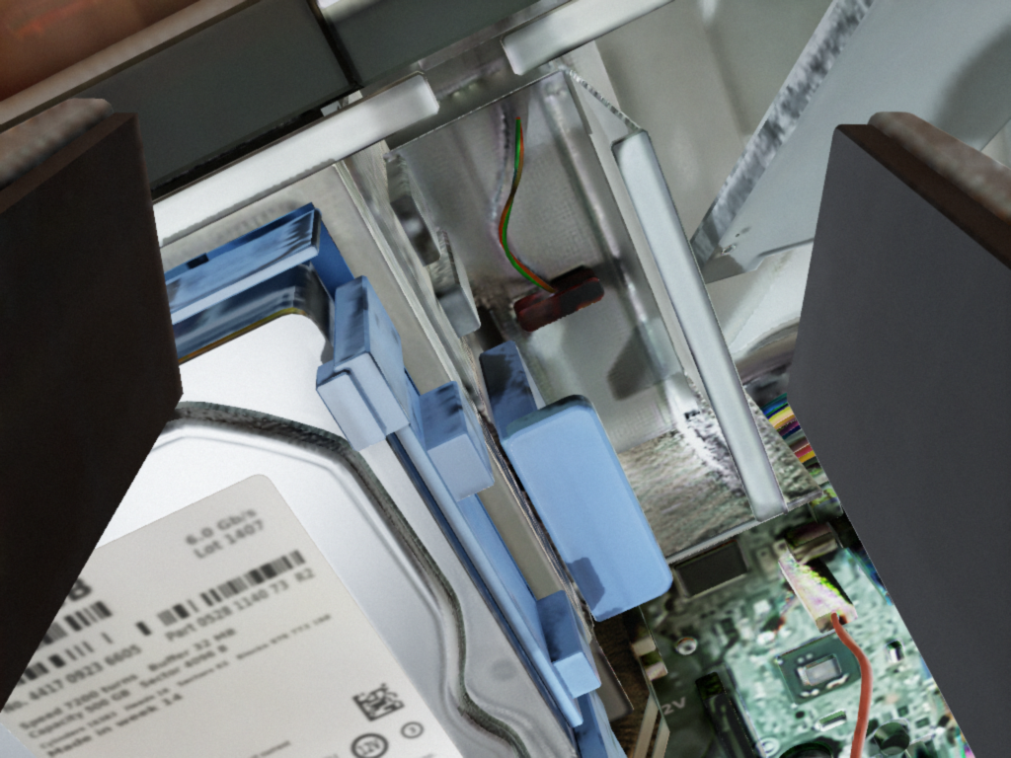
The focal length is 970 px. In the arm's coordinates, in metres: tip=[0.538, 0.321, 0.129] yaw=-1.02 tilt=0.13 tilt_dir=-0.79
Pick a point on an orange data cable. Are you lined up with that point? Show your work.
Orange data cable: at (863, 663)
Going straight down, the gripper lands at: (436, 112)
Error right in the picture ~ 0.121 m
Error up in the picture ~ -0.162 m
Picture right, in the arm's axes = (cos(yaw), sin(yaw)) = (cos(-1.02), sin(-1.02)) = (0.523, -0.852)
Picture up, in the arm's axes = (-sin(yaw), cos(yaw)) = (0.852, 0.523)
Move = error right * picture right + error up * picture up = 0.121 * (0.523, -0.852) + (-0.162) * (0.852, 0.523) = (-0.075, -0.188) m
Goal = tip + move = (0.538, 0.321) + (-0.075, -0.188) = (0.463, 0.133) m
Distance to move = sqrt((-0.075)**2 + (-0.188)**2) = 0.202 m
Lined up (within 0.02 m)? 0.202 >= 0.02, so no
